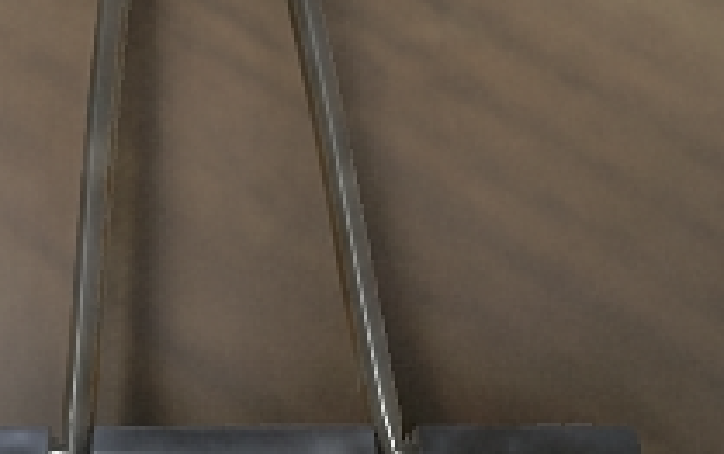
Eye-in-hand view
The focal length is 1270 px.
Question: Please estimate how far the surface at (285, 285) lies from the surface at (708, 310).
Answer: 1.2 inches.

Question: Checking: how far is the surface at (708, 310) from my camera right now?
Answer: 3.8 inches.

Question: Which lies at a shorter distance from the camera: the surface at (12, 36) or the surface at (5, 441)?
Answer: The surface at (5, 441).

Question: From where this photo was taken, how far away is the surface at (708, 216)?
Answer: 3.9 inches.

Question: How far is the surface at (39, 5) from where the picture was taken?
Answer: 3.9 inches.

